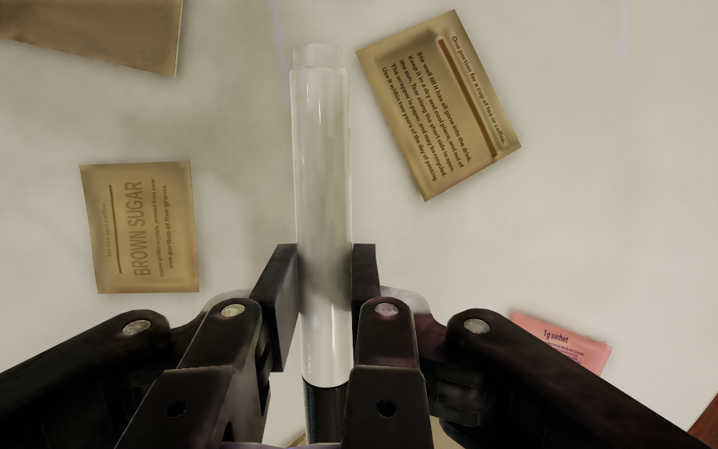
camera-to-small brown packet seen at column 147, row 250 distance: 17.2 centimetres
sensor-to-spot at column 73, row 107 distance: 15.8 centimetres
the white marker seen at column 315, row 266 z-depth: 11.1 centimetres
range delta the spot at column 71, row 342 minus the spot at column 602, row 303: -11.7 centimetres
